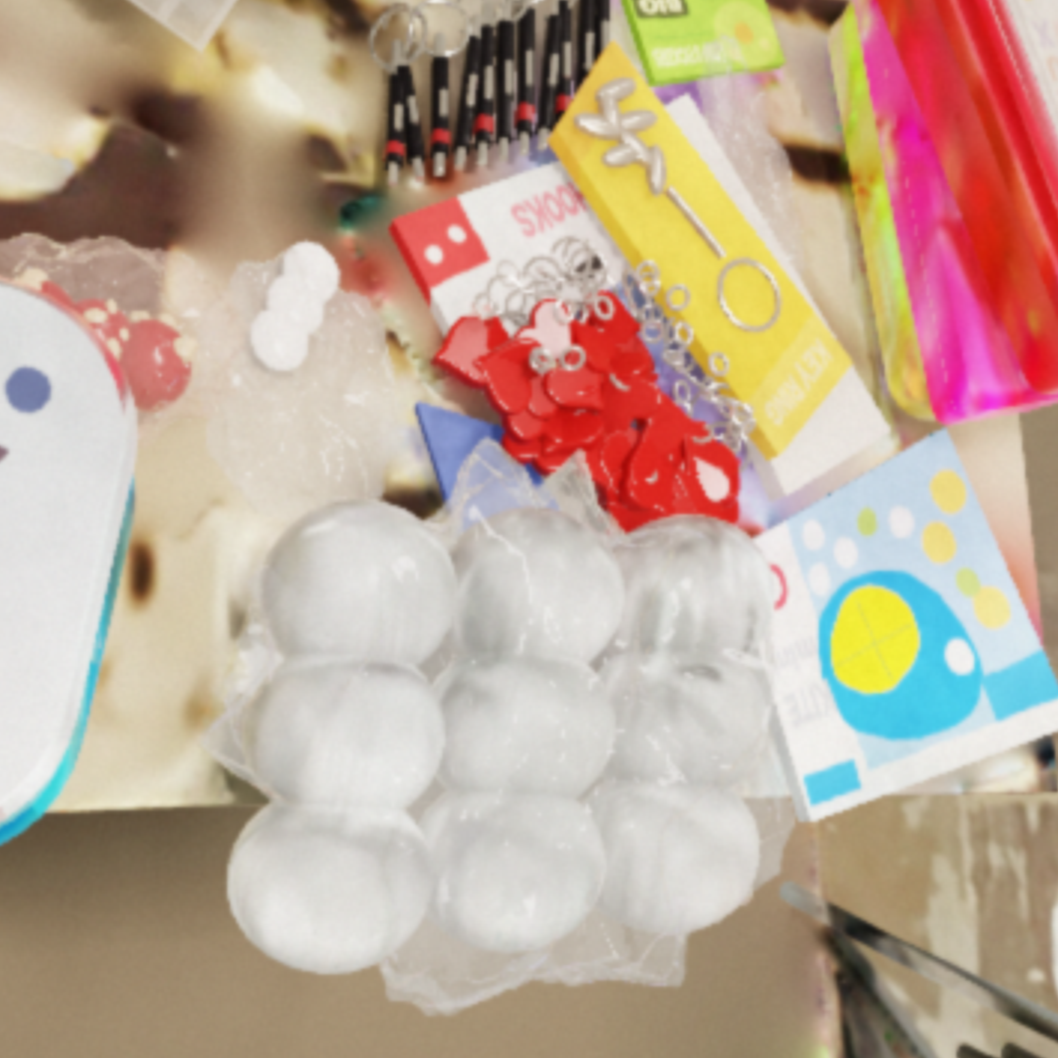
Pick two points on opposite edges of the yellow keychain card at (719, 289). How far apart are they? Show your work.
True size ≈ 16.1 cm
Edges: (576, 95), (812, 415)
Size in the image = √((812 - 576)² + (415 - 95)²) = 398 px
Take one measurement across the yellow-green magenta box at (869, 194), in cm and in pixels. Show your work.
True size ≈ 18.4 cm
Edges: (836, 21), (913, 415)
Size in the image = √((913 - 836)² + (415 - 21)²) = 401 px
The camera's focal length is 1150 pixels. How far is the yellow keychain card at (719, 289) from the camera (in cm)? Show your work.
Depth = focal length · true size / size in the image = 1150 · 16.1 / 398 = 46.5 cm
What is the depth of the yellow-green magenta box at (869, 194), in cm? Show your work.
Depth = focal length · true size / size in the image = 1150 · 18.4 / 401 = 52.8 cm
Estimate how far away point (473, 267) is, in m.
0.450
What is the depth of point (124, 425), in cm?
27.6
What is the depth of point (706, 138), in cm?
49.1
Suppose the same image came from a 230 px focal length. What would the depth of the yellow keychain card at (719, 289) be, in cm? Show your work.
Depth = focal length · true size / size in the image = 230 · 16.1 / 398 = 9.3 cm
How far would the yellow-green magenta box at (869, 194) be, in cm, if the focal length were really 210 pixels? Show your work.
Depth = focal length · true size / size in the image = 210 · 18.4 / 401 = 9.6 cm
